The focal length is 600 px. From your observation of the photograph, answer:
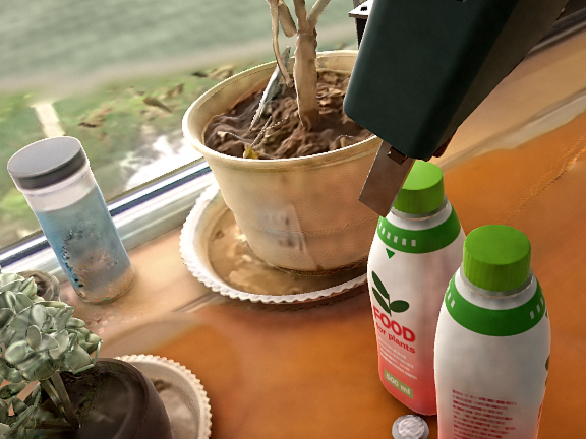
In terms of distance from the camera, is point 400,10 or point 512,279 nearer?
point 400,10

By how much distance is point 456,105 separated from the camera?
0.213 m

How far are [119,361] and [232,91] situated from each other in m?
0.288

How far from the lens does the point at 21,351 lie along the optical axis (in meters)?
0.344

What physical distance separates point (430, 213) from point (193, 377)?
9.31 inches

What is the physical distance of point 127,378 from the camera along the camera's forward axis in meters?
0.441

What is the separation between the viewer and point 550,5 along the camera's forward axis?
0.255 metres

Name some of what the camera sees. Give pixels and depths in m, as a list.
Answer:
- white saucer (211, 233): 0.637 m
- blue water bottle (86, 252): 0.551 m
- succulent (83, 388): 0.441 m

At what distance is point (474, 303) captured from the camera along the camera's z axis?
0.938 feet

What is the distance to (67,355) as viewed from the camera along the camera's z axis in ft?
1.174

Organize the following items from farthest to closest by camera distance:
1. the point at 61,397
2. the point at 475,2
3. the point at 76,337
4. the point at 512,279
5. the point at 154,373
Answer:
the point at 154,373 > the point at 61,397 > the point at 76,337 > the point at 512,279 > the point at 475,2

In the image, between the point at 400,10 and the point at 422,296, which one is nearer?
the point at 400,10

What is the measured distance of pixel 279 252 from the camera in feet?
1.772

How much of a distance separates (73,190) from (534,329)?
1.283ft

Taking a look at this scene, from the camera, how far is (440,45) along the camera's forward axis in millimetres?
197

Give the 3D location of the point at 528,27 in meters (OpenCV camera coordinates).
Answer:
(0.095, -0.077, 0.239)

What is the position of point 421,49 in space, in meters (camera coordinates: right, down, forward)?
(0.044, -0.058, 0.203)

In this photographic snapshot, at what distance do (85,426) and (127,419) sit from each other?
2.9cm
